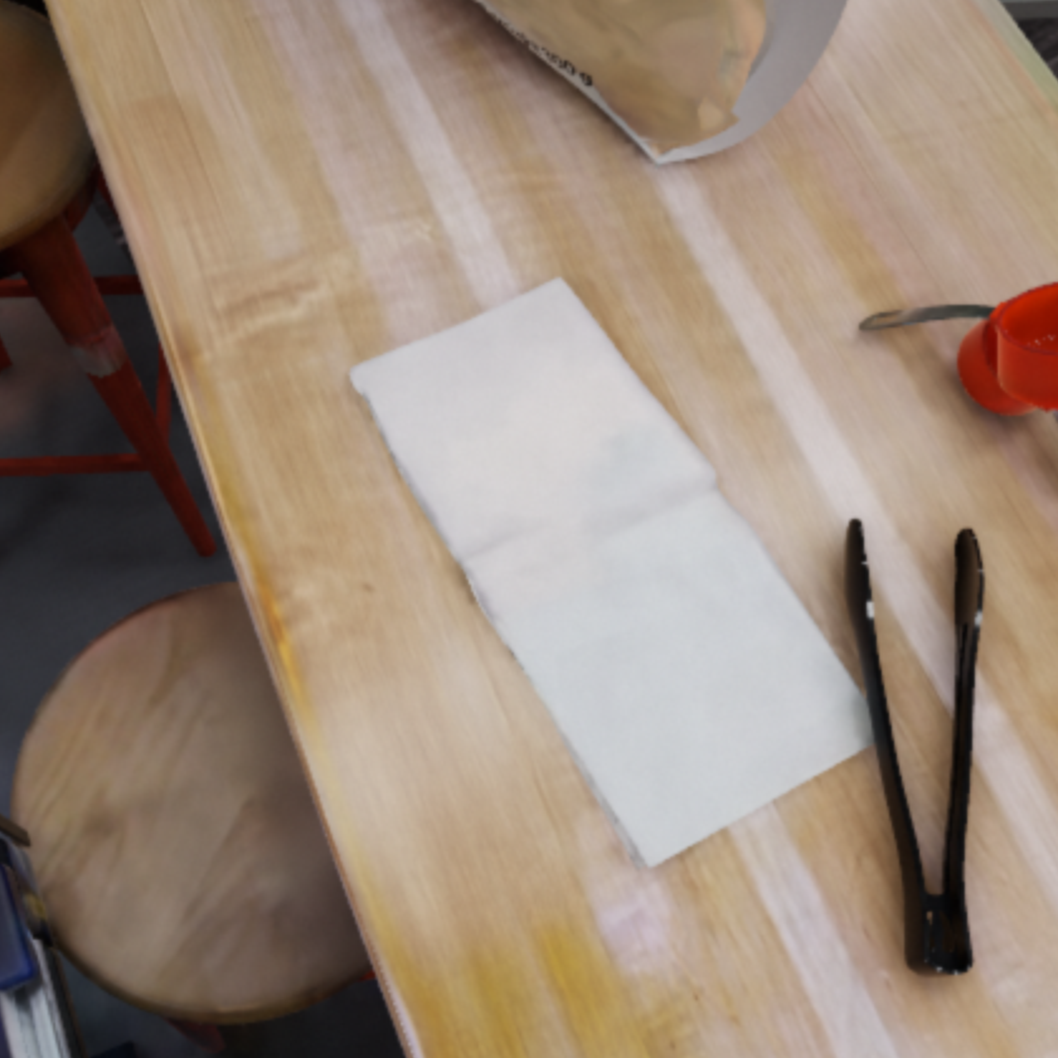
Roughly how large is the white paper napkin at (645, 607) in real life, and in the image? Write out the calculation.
True size ≈ 30.9 cm
Edges: (472, 317), (763, 804)
Apparent size = √((763 − 472)² + (804 − 317)²) = 567 px
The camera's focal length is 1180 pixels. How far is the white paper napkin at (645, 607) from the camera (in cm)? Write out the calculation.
Distance from the camera = focal length × true size / apparent size = 1180 × 30.9 / 567 = 64.3 cm
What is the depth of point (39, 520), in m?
1.67
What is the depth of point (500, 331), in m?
0.67
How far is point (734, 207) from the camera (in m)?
0.71
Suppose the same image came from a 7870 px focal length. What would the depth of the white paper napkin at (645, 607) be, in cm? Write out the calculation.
Distance from the camera = focal length × true size / apparent size = 7870 × 30.9 / 567 = 428.9 cm
